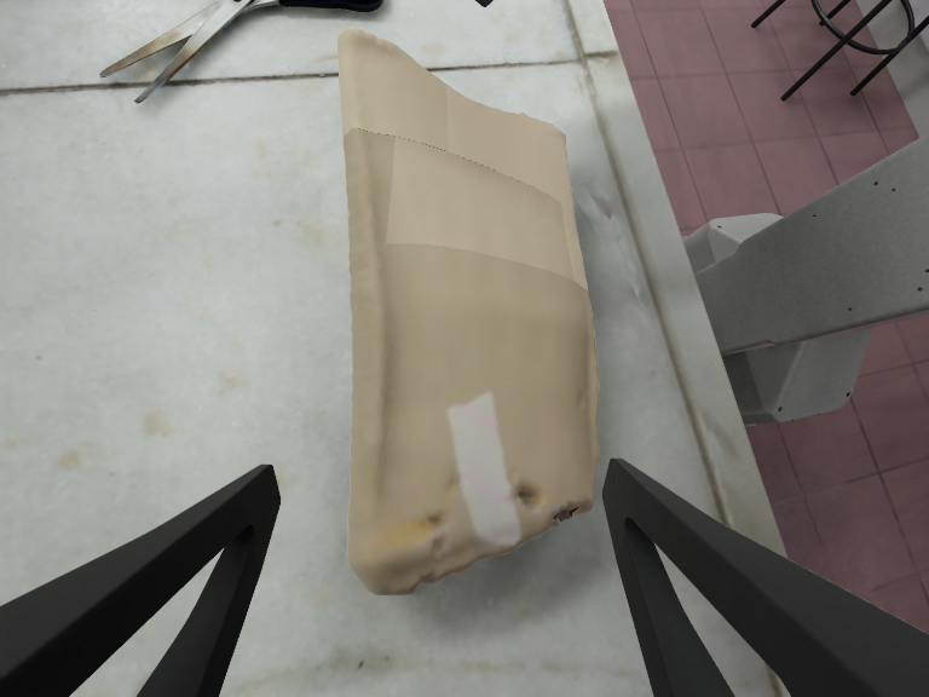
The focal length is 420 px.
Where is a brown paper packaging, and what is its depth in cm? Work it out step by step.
Position in the image: (525, 454)
Opposite edges: (471, 161), (473, 563)
Apparent span = sqrt((473 - 471)^2 + (563 - 161)^2) = 402 px
Actual span ≈ 16.4 cm
Distance = focal length * actual span / apparent span = 420 * 16.4 / 402 = 17.1 cm
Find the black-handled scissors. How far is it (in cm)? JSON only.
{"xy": [206, 18], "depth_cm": 25.6}
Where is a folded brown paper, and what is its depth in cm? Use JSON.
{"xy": [404, 110], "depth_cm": 17.2}
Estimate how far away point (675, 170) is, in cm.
143.9
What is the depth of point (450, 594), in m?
0.214
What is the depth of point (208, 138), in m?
0.246
